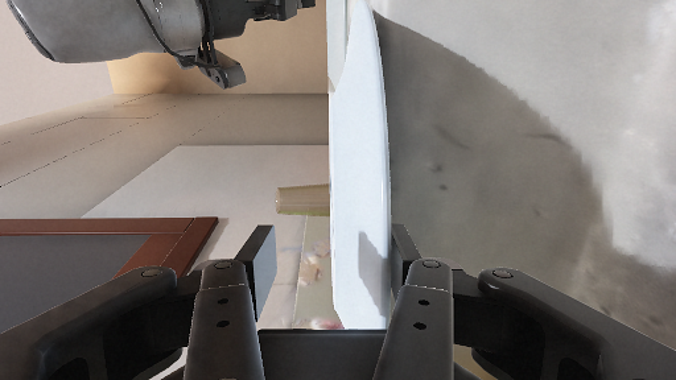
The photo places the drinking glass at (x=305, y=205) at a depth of 0.654 m.
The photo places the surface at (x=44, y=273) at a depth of 0.581 m.
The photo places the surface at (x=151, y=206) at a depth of 0.815 m.
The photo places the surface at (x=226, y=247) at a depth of 0.660 m.
